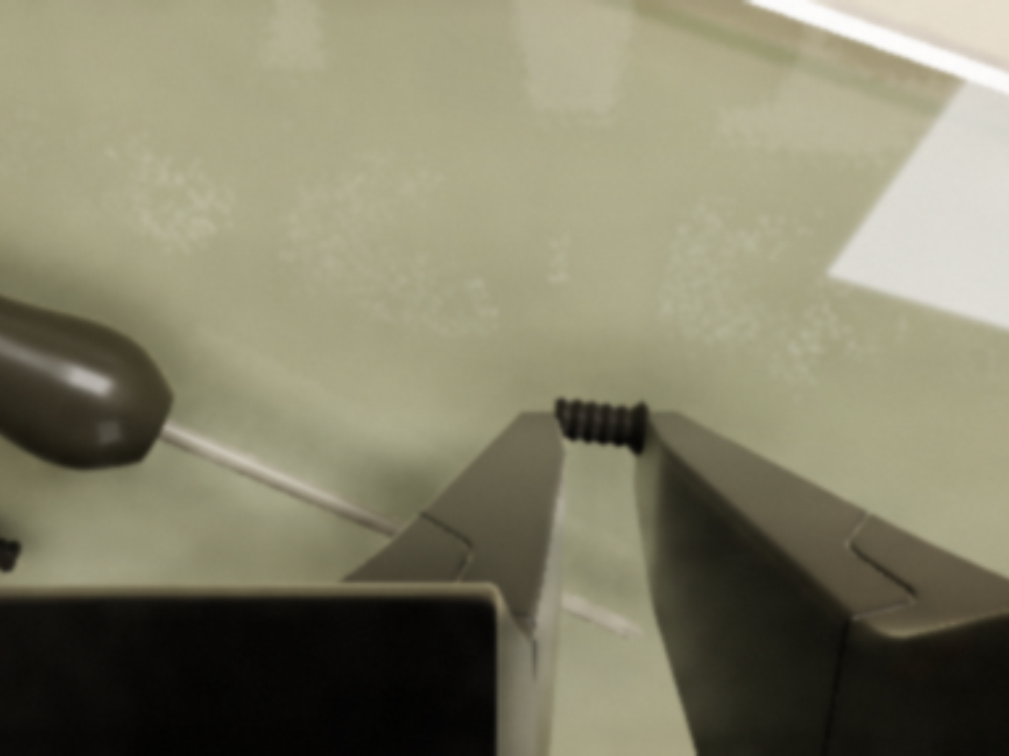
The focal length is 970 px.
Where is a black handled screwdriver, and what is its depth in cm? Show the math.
Position in the image: (106, 405)
Edge pixels: (54, 464), (119, 331)
Apparent span = √((119 − 54)² + (464 − 331)²) = 148 px
Physical span ≈ 1.6 cm
Distance = focal length × physical span / apparent span = 970 × 1.6 / 148 = 10.5 cm
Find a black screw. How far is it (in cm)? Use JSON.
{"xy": [610, 423], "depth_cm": 10.4}
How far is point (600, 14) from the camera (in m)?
0.09
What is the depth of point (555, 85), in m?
0.09
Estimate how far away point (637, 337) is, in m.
0.11
